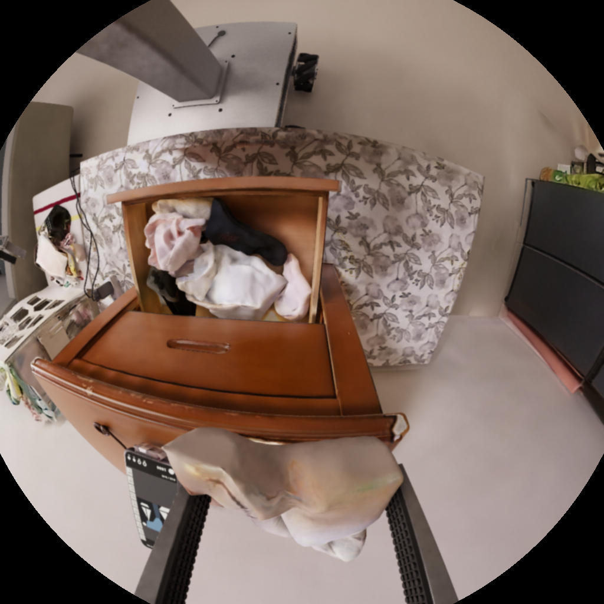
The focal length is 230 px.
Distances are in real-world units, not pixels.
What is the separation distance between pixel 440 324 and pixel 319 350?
0.61 metres

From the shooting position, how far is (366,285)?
650mm

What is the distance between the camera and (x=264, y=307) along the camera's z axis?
0.43 m

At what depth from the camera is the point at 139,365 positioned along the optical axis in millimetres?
258

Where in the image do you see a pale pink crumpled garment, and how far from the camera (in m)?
[169,229], 0.329 m

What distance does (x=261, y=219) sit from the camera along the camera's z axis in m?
0.40

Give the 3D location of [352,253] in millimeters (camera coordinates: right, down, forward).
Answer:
(135, -130, 605)

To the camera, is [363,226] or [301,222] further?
[363,226]

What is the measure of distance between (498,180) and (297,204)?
1.31 metres

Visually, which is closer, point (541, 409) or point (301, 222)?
point (301, 222)

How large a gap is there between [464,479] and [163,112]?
1458 millimetres

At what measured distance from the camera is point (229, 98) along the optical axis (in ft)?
1.66

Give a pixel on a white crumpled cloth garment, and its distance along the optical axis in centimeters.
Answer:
[186, 283], 36.7 centimeters

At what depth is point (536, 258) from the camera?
0.85 meters

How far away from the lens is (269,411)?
219 millimetres

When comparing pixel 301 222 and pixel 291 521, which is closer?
pixel 291 521

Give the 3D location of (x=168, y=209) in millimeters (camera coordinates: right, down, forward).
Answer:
(-221, -152, 320)

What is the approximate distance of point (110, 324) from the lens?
0.32m

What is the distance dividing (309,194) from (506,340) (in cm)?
143.6
